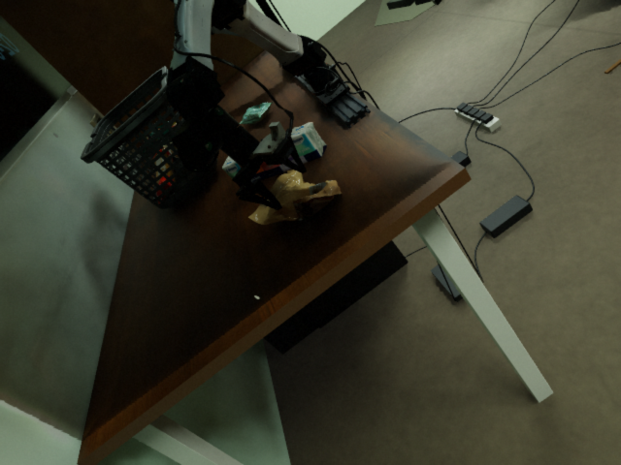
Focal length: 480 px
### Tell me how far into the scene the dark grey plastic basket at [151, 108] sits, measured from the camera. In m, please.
approximately 1.216 meters

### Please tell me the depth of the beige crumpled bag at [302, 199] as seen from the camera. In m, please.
approximately 0.867 meters

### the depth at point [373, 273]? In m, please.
approximately 1.763 meters

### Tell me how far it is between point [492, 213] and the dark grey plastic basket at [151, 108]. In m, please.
approximately 1.143 meters

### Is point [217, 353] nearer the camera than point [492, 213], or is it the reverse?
point [217, 353]

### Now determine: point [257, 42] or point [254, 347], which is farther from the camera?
point [254, 347]

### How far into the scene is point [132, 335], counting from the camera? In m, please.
approximately 1.026 meters

